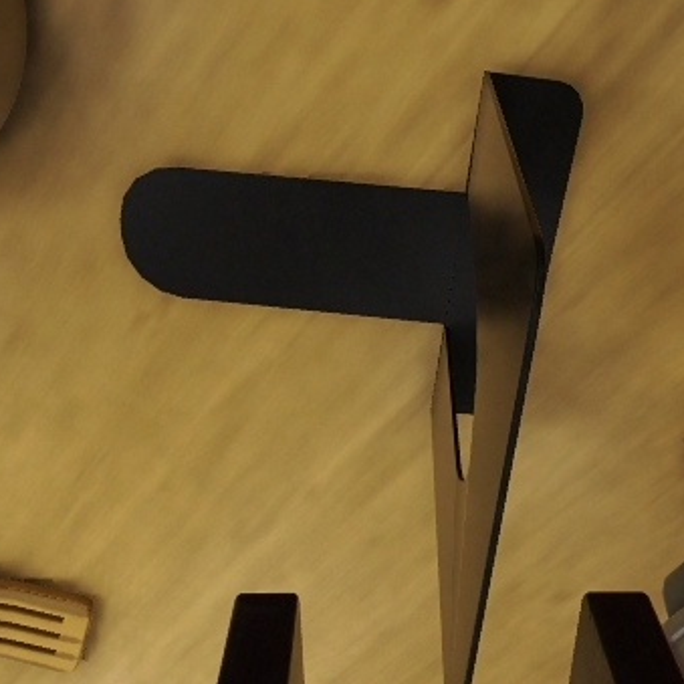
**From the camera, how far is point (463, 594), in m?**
0.166 m

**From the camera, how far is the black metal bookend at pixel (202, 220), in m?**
0.275 m

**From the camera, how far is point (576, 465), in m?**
0.313 m

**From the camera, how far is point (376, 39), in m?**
0.250 m

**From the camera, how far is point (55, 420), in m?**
0.315 m

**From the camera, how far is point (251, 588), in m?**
0.350 m

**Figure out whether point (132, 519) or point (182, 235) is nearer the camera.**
Point (182, 235)

